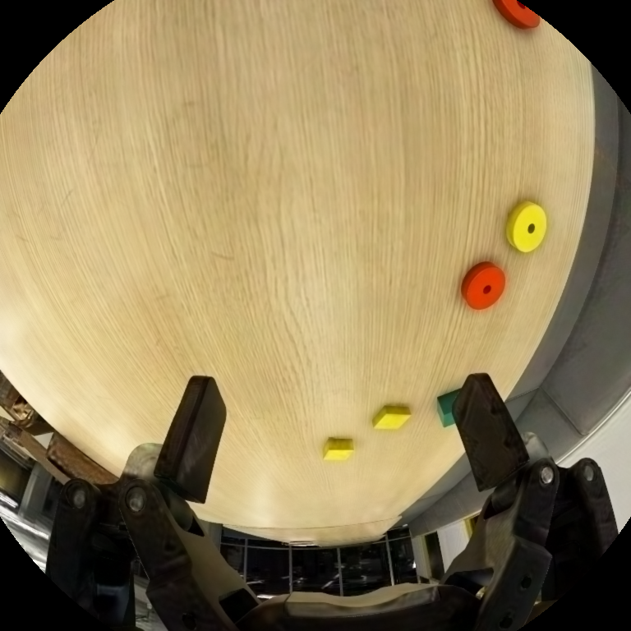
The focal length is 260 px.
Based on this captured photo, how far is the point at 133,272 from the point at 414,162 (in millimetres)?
192

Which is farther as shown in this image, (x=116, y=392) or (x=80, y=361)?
(x=116, y=392)

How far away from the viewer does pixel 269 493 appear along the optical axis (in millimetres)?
450

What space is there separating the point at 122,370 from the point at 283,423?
0.182 metres

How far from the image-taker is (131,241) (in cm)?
13.4

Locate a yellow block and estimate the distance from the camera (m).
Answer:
[343,452], 0.280 m

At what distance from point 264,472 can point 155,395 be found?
230mm

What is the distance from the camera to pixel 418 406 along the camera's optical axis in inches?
10.07

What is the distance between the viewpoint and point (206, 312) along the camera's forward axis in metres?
0.171

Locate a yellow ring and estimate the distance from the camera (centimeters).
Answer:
(524,220), 12.4 centimeters

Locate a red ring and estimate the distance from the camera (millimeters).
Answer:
(484, 274), 149 millimeters

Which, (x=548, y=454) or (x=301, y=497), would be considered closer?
(x=548, y=454)

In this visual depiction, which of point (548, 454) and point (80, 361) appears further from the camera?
point (80, 361)

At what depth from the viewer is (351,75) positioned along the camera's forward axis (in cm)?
8.8

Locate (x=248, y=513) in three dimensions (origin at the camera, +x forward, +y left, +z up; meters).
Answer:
(0.641, 0.216, -0.640)

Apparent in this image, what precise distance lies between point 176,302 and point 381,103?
7.06 inches

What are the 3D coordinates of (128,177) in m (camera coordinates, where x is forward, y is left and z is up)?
(0.110, 0.112, 0.083)

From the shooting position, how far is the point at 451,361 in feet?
0.704

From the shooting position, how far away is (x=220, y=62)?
0.260 ft

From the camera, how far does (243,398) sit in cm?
23.1
